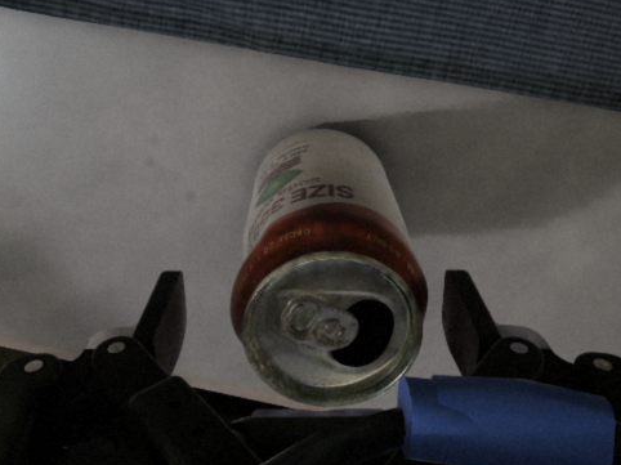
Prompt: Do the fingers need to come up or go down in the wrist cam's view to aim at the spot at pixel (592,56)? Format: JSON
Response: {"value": "up"}

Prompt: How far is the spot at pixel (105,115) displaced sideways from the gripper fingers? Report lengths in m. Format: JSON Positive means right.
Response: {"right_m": -0.100}

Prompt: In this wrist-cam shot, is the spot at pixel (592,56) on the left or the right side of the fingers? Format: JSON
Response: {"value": "right"}

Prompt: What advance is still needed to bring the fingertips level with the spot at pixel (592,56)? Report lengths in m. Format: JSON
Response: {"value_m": 0.086}

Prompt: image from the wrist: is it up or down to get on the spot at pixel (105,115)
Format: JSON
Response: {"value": "up"}

